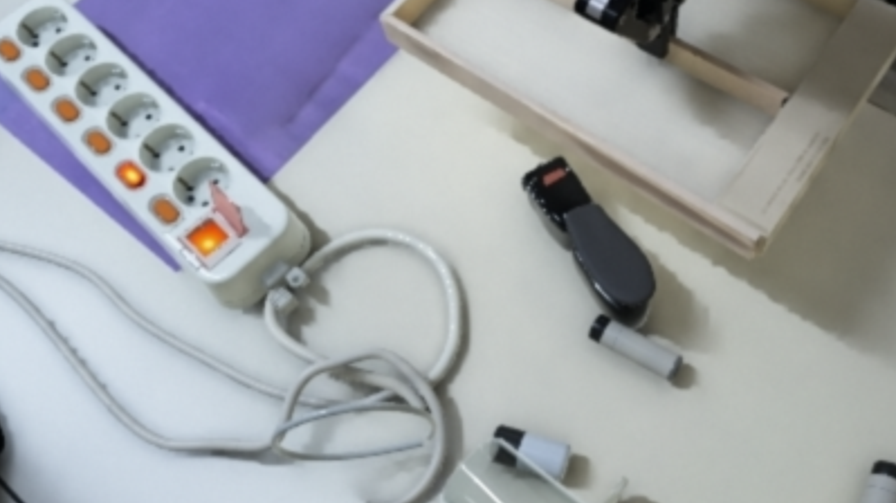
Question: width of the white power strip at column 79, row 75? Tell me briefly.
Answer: About 7.7 cm across.

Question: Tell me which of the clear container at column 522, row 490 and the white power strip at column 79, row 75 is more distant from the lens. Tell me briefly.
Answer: The white power strip, I'd say.

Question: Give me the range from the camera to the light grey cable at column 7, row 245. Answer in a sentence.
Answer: The depth is 67.8 cm.

